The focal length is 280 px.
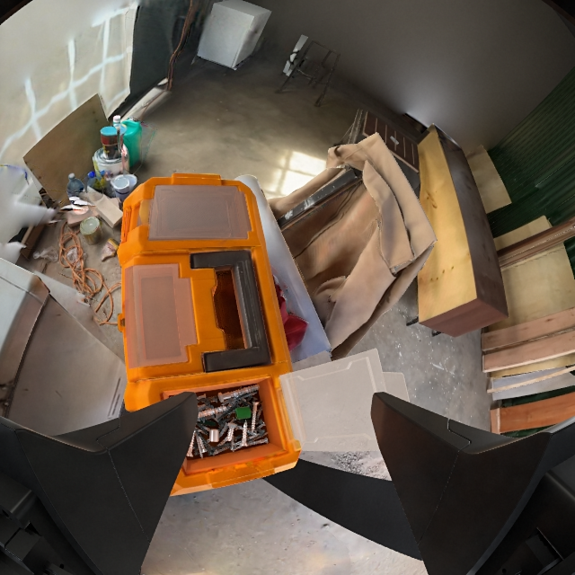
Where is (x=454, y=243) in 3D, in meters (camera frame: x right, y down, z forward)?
(0.931, -0.243, 1.385)

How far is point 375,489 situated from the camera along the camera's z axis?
19.30 inches

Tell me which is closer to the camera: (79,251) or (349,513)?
(349,513)

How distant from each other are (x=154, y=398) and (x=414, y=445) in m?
0.275

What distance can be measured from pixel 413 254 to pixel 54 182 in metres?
1.469

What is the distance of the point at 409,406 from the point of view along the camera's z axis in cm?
7.7

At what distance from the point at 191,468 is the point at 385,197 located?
43.7 cm

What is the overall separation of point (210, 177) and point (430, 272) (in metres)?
1.477

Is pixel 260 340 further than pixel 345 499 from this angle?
No

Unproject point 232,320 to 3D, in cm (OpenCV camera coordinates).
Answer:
(-7.3, 4.4, 37.1)

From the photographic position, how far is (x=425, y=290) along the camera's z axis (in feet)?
4.996

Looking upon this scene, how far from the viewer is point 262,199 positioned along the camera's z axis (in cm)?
59.3

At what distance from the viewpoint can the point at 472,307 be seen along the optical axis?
1.223 m

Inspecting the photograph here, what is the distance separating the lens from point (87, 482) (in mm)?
37

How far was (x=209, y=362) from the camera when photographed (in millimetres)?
302

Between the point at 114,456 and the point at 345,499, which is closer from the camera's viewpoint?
the point at 114,456

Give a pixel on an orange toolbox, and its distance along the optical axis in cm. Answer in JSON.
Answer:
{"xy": [215, 253], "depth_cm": 35.6}

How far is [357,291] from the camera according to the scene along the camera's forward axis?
0.473m
